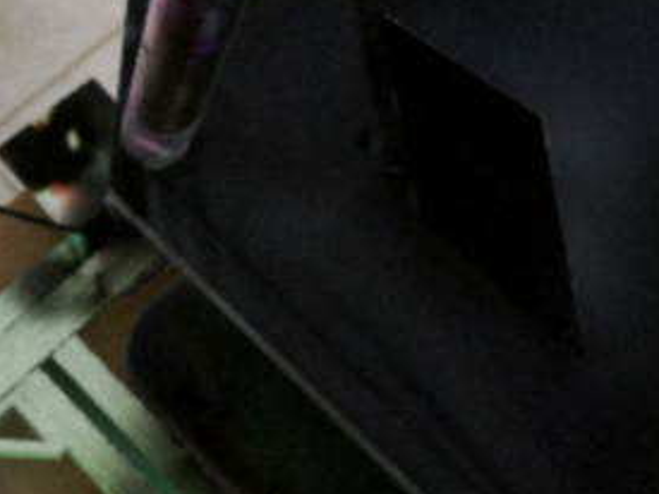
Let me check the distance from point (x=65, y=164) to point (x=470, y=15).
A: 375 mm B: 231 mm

B: 231 mm

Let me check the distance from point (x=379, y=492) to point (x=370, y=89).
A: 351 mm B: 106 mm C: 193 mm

C: 193 mm

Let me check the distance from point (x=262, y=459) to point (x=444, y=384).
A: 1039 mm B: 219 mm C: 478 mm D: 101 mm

D: 101 mm

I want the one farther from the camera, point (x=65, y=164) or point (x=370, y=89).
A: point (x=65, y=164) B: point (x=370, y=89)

A: point (x=65, y=164)

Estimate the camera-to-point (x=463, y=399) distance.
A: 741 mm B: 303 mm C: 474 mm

C: 474 mm

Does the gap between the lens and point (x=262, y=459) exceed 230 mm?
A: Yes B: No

A: Yes

